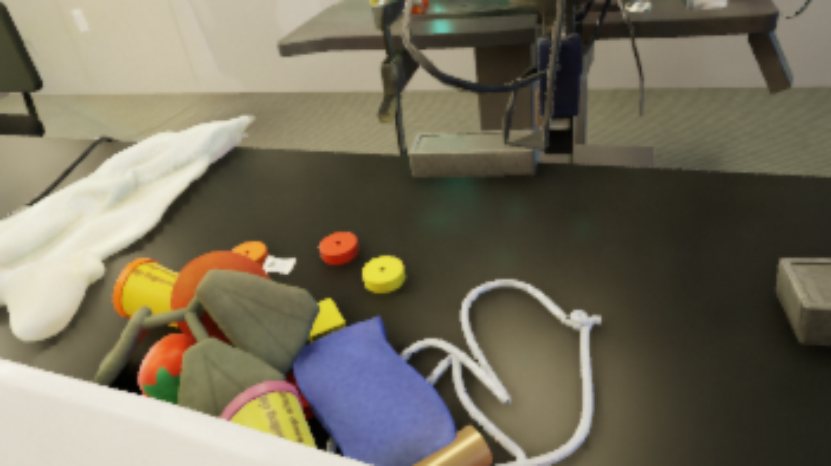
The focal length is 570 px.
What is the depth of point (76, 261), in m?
0.531
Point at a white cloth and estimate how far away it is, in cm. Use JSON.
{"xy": [93, 221], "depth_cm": 59.8}
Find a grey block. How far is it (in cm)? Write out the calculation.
Location: (465, 152)
Edge pixels: (409, 153), (536, 153)
Size in pixels = 536 - 409 = 127 px
True size ≈ 12.7 cm
Distance from the camera = focal length · true size / size in pixels = 570 · 12.7 / 127 = 57.0 cm
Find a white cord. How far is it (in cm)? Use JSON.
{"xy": [479, 370], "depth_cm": 35.7}
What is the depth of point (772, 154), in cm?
182.3
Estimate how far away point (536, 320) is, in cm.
39.9
